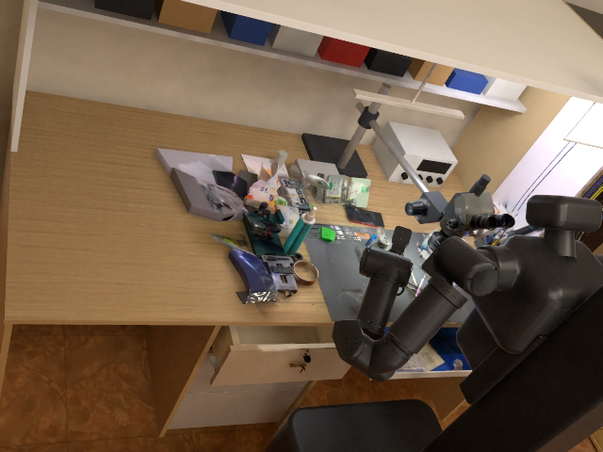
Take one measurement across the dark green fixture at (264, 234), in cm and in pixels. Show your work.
Real size ≈ 16.0 cm
Edges: (262, 201), (266, 255)
Size in the image = sqrt((266 - 262)^2 + (255 - 201)^2) = 54 px
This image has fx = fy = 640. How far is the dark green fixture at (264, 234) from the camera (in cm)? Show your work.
Distance from the camera = focal length * real size / size in the image = 640 * 16.0 / 54 = 189.6 cm
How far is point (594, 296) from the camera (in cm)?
130.6
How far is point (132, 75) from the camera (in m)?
2.088
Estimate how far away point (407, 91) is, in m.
2.456
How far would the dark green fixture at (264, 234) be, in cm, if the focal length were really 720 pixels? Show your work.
Distance from the camera = focal length * real size / size in the image = 720 * 16.0 / 54 = 213.3 cm
